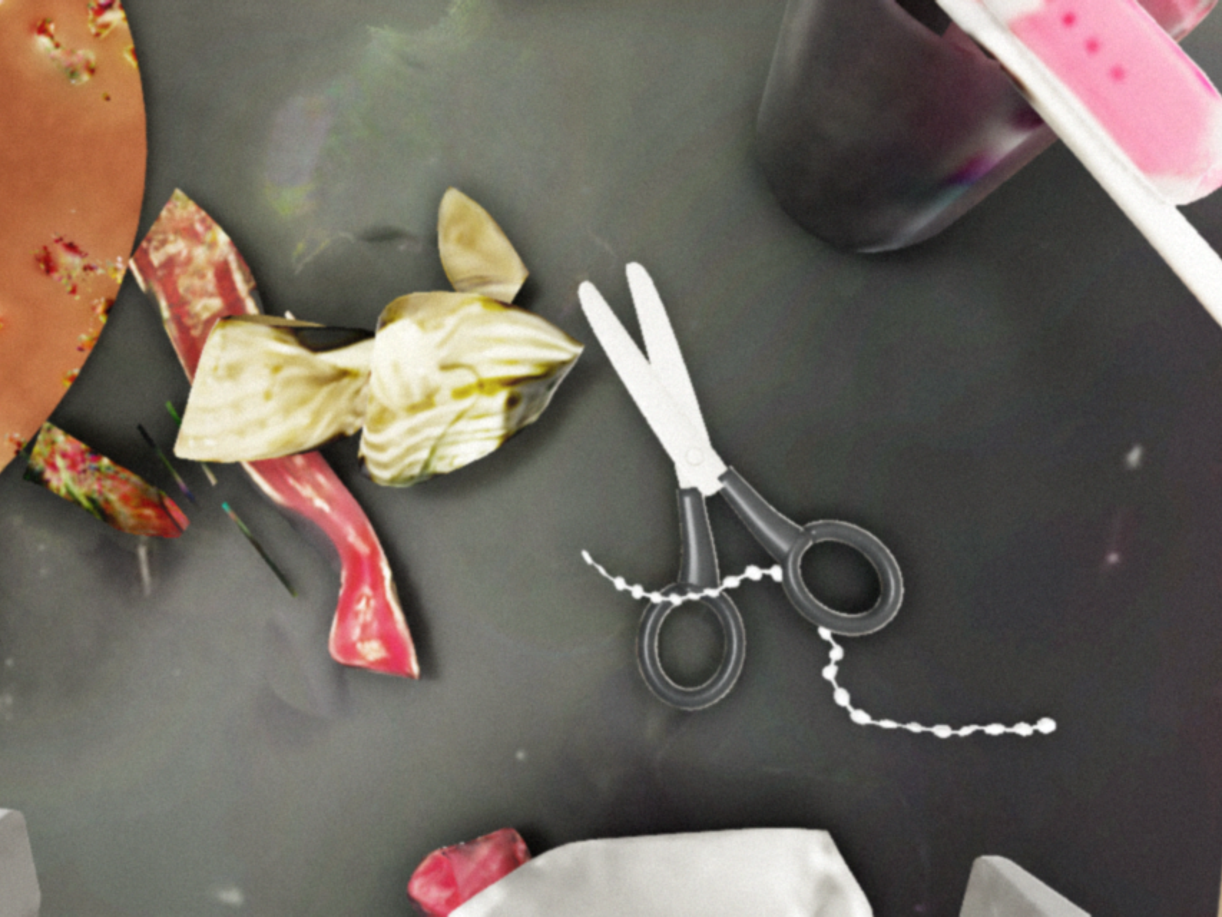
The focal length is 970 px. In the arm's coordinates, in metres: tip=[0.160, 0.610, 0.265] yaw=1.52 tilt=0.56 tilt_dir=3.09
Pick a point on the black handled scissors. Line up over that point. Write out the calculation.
Black handled scissors: pixel (691, 443)
Going straight down, the gripper lands at: (529, 717)
Error right in the picture ≈ 0.045 m
Error up in the picture ≈ 0.082 m
Picture right, in the arm's axes = (cos(yaw), sin(yaw)) = (cos(1.52), sin(1.52)) = (0.051, 0.999)
Picture up, in the arm's axes = (-sin(yaw), cos(yaw)) = (-0.999, 0.051)
Move = error right * picture right + error up * picture up = 0.045 * (0.051, 0.999) + 0.082 * (-0.999, 0.051) = (-0.080, 0.049) m
Goal = tip + move = (0.160, 0.610) + (-0.080, 0.049) = (0.080, 0.659) m
Distance to move = sqrt((-0.080)^2 + 0.049^2) = 0.094 m
Lined up before the move (within 0.02 m)? 0.094 >= 0.02, so no
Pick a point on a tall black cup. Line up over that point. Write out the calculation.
Tall black cup: pixel (906, 148)
Going straight down, the gripper lands at: (529, 717)
Error right in the picture ≈ 0.085 m
Error up in the picture ≈ 0.142 m
Picture right, in the arm's axes = (cos(yaw), sin(yaw)) = (cos(1.52), sin(1.52)) = (0.051, 0.999)
Picture up, in the arm's axes = (-sin(yaw), cos(yaw)) = (-0.999, 0.051)
Move = error right * picture right + error up * picture up = 0.085 * (0.051, 0.999) + 0.142 * (-0.999, 0.051) = (-0.138, 0.092) m
Goal = tip + move = (0.160, 0.610) + (-0.138, 0.092) = (0.022, 0.702) m
Distance to move = sqrt((-0.138)^2 + 0.092^2) = 0.166 m
Lined up before the move (within 0.02 m)? 0.166 >= 0.02, so no
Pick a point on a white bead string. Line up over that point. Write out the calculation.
White bead string: pixel (828, 672)
Going straight down, the gripper lands at: (529, 717)
Error right in the picture ≈ 0.086 m
Error up in the picture ≈ 0.016 m
Picture right, in the arm's axes = (cos(yaw), sin(yaw)) = (cos(1.52), sin(1.52)) = (0.051, 0.999)
Picture up, in the arm's axes = (-sin(yaw), cos(yaw)) = (-0.999, 0.051)
Move = error right * picture right + error up * picture up = 0.086 * (0.051, 0.999) + 0.016 * (-0.999, 0.051) = (-0.012, 0.087) m
Goal = tip + move = (0.160, 0.610) + (-0.012, 0.087) = (0.148, 0.697) m
Distance to move = sqrt((-0.012)^2 + 0.087^2) = 0.088 m
Lined up before the move (within 0.02 m)? 0.088 >= 0.02, so no
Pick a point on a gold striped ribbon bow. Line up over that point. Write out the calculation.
Gold striped ribbon bow: pixel (484, 363)
Going straight down, the gripper lands at: (529, 717)
Error right in the picture ≈ -0.016 m
Error up in the picture ≈ 0.097 m
Picture right, in the arm's axes = (cos(yaw), sin(yaw)) = (cos(1.52), sin(1.52)) = (0.051, 0.999)
Picture up, in the arm's axes = (-sin(yaw), cos(yaw)) = (-0.999, 0.051)
Move = error right * picture right + error up * picture up = -0.016 * (0.051, 0.999) + 0.097 * (-0.999, 0.051) = (-0.098, -0.011) m
Goal = tip + move = (0.160, 0.610) + (-0.098, -0.011) = (0.062, 0.599) m
Distance to move = sqrt((-0.098)^2 + (-0.011)^2) = 0.099 m
Lined up before the move (within 0.02 m)? 0.099 >= 0.02, so no
